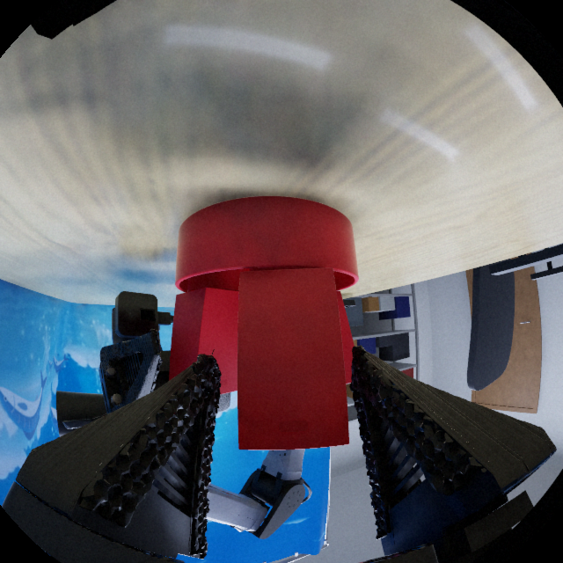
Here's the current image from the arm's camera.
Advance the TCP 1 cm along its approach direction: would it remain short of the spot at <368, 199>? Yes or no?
Yes
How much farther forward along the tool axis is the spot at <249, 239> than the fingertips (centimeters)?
~1.6 cm
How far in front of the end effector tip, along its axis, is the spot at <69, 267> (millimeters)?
~90 mm
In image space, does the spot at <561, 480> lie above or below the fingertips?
Below
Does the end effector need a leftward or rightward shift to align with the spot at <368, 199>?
Right
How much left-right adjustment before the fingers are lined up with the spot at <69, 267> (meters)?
0.195 m to the left
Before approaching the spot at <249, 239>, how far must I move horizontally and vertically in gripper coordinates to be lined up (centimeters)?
1.3 cm to the left / 4.7 cm up
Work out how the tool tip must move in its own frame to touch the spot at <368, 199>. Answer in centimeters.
3.7 cm to the right / 6.2 cm up / 3.0 cm forward
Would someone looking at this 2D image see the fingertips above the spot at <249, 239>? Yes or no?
No
